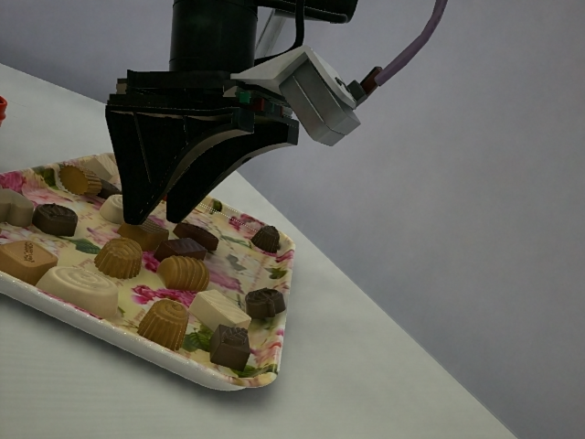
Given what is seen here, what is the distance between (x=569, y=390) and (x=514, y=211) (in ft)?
0.539

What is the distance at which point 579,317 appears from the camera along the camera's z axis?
387 millimetres

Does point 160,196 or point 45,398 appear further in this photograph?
point 160,196

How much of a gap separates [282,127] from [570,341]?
11.65 inches

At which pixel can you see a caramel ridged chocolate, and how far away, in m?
[167, 271], 0.307 m

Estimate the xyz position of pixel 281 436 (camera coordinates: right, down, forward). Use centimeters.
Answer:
(-0.6, 10.8, 23.2)

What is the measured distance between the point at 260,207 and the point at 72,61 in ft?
1.382

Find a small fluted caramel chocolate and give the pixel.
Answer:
[80,182]

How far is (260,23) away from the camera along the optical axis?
0.890m

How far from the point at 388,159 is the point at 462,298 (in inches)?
8.13

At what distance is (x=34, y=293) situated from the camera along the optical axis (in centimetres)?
21.7

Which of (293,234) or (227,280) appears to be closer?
(227,280)

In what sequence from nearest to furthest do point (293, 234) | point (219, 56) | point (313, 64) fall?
point (313, 64), point (219, 56), point (293, 234)

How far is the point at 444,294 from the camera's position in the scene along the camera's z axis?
1.604ft

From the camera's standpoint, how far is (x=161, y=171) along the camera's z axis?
1.035ft

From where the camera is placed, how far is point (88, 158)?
1.415 ft

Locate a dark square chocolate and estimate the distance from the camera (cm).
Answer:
(221, 350), 25.3 cm

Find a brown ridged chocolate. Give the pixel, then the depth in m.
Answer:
(119, 255), 0.286 m

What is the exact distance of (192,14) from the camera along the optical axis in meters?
0.296

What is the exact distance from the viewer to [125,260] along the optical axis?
28.8 centimetres

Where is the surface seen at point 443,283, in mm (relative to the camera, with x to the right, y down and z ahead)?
(159, 68, 493)
